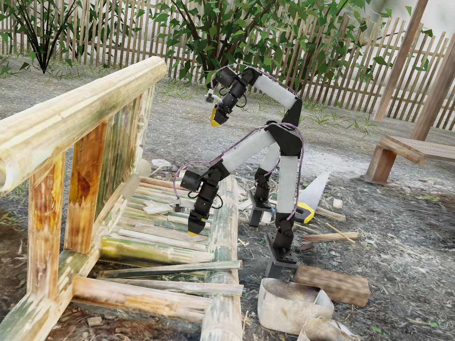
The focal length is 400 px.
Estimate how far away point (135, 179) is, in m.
1.92
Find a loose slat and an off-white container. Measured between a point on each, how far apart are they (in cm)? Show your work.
Loose slat: pixel (210, 267), depth ~ 130.7 cm
Off-white container: pixel (289, 311), depth ~ 121.8 cm
Gap in the image plane ~ 26.3 cm
Depth gap = 130.7 - 121.8 = 8.9 cm
Straight-line distance = sqrt(gap in the image plane**2 + depth gap**2) = sqrt(26.3**2 + 8.9**2) = 27.8 cm
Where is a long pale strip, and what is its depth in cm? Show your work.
Position in the image: (167, 241)
Opposite edges: (119, 231), (205, 248)
Span in the image = sqrt((205 - 119)**2 + (248 - 231)**2) = 88 px
Actual span ~ 31.8 cm
Distance from the camera = focal length * actual span / span in the image = 400 * 31.8 / 88 = 144.5 cm
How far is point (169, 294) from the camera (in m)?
1.17
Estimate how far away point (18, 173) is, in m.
0.65
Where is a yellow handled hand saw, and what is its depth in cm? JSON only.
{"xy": [313, 197], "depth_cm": 215.2}
